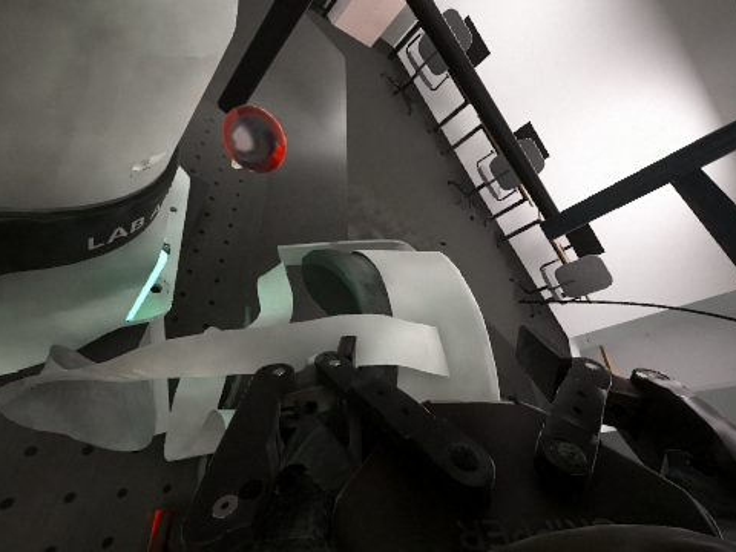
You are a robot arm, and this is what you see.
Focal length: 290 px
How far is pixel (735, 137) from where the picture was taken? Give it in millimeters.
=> 308 millimeters
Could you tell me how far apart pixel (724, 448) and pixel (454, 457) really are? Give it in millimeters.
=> 75 millimeters
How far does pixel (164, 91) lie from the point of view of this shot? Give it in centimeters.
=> 8.7 centimeters
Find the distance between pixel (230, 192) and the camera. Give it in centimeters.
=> 37.4 centimeters
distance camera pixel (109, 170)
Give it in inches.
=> 4.0 inches
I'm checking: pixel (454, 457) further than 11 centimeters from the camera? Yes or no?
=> no
